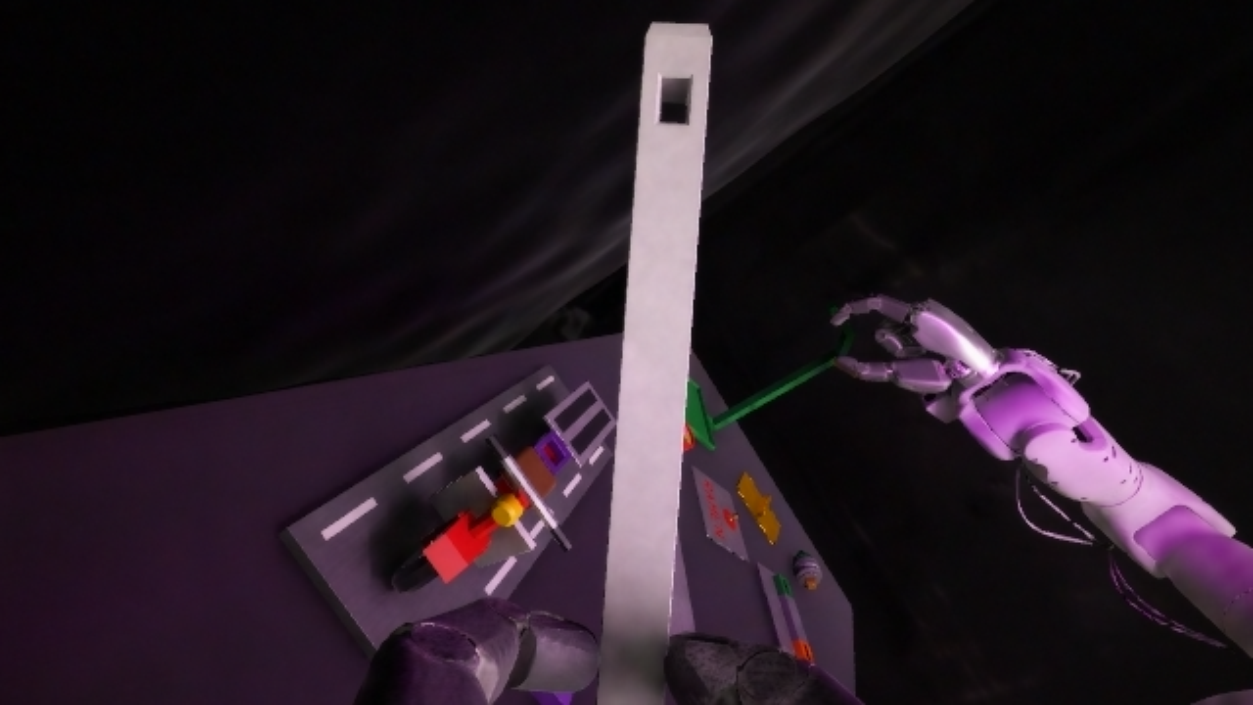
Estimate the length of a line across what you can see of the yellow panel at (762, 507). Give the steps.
Real size ≈ 10.4 cm
Endpoints: (742, 475), (778, 533)
Size in pixels = sqrt((778 - 742)^2 + (533 - 475)^2) = 68 px
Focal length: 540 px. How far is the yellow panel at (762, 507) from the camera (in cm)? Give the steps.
Depth = focal length * real size / size in pixels = 540 * 10.4 / 68 = 82.6 cm
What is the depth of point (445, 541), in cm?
26.4
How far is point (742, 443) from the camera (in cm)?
96.4
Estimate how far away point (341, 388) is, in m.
0.337
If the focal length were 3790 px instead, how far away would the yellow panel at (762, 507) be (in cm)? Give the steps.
Depth = focal length * real size / size in pixels = 3790 * 10.4 / 68 = 579.6 cm
